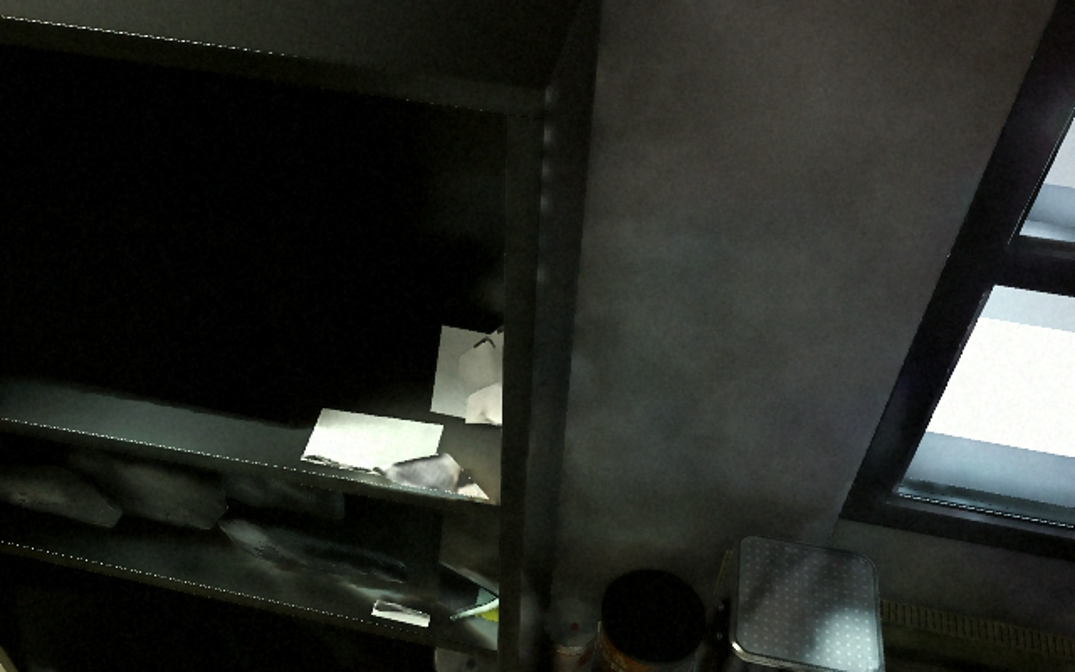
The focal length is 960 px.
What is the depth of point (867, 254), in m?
1.123
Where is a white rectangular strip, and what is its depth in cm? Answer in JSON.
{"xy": [388, 612], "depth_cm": 132.6}
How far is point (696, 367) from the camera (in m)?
1.299
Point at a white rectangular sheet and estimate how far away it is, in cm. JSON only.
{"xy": [360, 447], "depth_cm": 114.4}
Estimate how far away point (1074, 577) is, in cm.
158.5
